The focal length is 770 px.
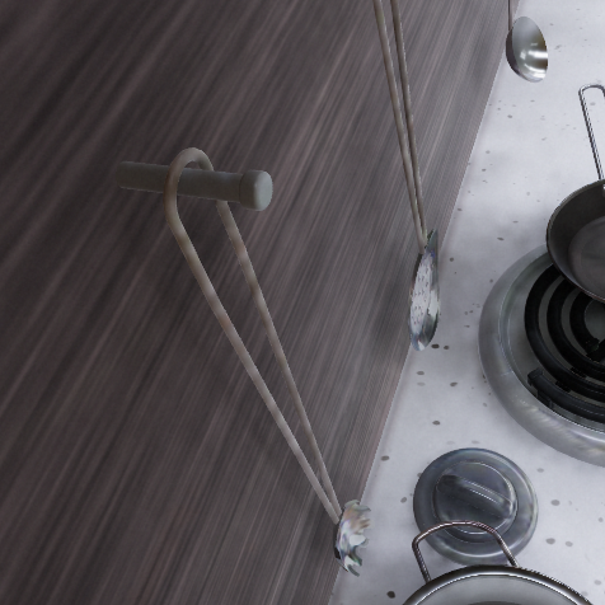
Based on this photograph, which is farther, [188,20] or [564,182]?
[564,182]

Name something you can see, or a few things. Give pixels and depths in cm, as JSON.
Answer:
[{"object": "soup ladle", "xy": [530, 40], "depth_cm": 43.0}, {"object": "silver slotted skimmer", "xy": [418, 303], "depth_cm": 32.8}, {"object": "small silver hanging utensil", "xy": [347, 538], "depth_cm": 29.0}]

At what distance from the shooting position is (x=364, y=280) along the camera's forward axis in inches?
11.68

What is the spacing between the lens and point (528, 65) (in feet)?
1.42

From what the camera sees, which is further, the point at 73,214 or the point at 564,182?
the point at 564,182

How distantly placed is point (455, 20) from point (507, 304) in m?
0.14

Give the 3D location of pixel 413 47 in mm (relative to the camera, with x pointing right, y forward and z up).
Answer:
(44, 308, 101)

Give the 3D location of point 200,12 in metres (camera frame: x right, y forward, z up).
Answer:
(-0.021, 0.157, 0.060)

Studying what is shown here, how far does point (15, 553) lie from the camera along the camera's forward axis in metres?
0.13

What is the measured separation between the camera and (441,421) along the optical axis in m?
0.36

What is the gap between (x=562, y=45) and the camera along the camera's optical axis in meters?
0.50

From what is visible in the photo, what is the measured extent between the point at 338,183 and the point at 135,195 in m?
0.12

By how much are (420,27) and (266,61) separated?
0.475 ft

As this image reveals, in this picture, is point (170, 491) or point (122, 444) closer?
point (122, 444)

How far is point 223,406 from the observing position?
0.20m

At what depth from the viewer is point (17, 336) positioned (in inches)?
4.82

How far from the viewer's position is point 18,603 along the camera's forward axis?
13.4 cm
